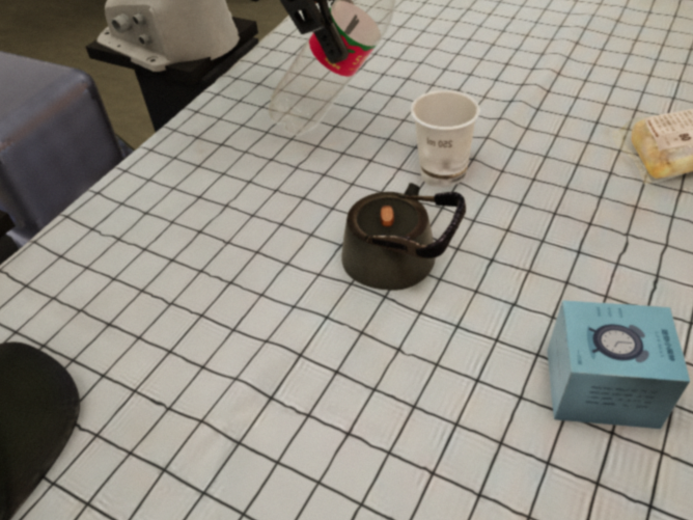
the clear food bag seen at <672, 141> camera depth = 70 centimeters
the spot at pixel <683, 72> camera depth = 87 centimeters
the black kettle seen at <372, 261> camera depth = 60 centimeters
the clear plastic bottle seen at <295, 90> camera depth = 70 centimeters
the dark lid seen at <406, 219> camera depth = 61 centimeters
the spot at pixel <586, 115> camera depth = 81 centimeters
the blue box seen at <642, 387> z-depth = 46 centimeters
